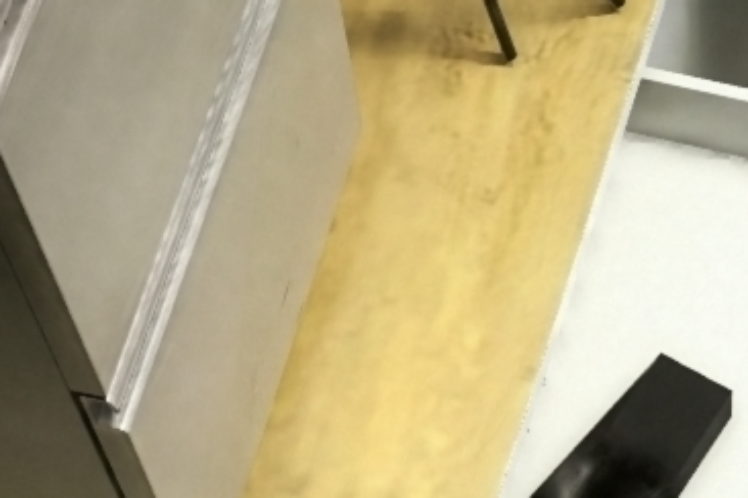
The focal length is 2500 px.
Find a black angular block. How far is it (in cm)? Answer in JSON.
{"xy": [630, 452], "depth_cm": 180.1}
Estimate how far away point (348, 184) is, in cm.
179.9
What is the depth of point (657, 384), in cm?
182.2
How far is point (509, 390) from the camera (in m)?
1.722
